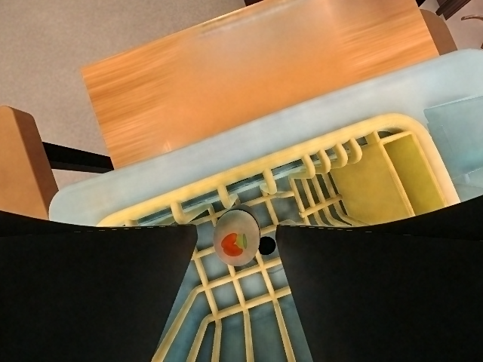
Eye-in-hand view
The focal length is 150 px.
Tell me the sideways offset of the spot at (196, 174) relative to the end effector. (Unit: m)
Left 0.022 m
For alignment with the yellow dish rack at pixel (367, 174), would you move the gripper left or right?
Right
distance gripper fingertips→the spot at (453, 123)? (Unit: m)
0.128 m
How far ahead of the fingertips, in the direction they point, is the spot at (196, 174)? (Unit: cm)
0.5 cm
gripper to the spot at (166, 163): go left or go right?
Left
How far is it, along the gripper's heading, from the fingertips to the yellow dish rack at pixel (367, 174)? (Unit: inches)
0.4 in
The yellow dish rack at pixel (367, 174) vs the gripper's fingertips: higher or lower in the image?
Higher
